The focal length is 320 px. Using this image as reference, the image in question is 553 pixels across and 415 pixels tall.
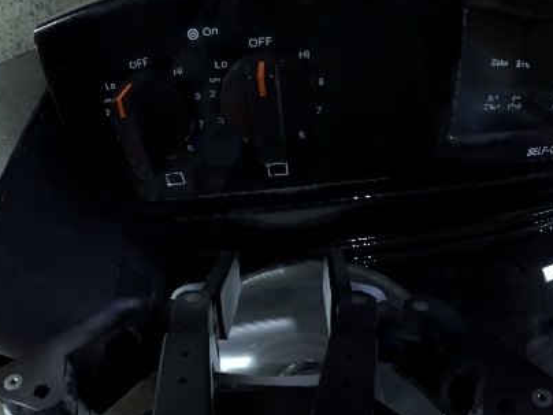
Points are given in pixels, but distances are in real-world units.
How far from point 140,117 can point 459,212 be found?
319 mm

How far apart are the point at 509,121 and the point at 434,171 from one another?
0.072 m

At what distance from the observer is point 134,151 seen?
0.153 metres

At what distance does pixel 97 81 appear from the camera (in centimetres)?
16.1

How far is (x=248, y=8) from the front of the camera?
138 millimetres

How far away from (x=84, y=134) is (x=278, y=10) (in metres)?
0.150

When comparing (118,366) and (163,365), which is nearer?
(163,365)

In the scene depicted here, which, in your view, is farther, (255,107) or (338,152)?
(338,152)

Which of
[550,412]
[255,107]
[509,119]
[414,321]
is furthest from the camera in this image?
[509,119]

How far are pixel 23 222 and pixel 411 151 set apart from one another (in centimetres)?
25.5

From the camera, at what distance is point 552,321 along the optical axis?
259 mm

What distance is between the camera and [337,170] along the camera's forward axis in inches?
8.15

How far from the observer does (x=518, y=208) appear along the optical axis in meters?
0.317

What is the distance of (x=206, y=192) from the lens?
0.717 ft

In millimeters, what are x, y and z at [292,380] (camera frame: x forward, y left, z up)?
(68, -3, -41)

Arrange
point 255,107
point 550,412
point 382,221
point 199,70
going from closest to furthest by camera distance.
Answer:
point 550,412
point 255,107
point 199,70
point 382,221

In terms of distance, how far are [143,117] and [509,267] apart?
0.402m

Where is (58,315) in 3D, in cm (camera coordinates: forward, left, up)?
(18.1, 15.5, -8.2)

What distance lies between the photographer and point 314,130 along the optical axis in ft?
0.613

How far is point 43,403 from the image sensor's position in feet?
0.157

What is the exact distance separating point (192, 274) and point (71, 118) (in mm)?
219

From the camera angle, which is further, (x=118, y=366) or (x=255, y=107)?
(x=255, y=107)

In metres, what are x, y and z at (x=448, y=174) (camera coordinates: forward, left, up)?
(0.217, -0.132, 0.023)
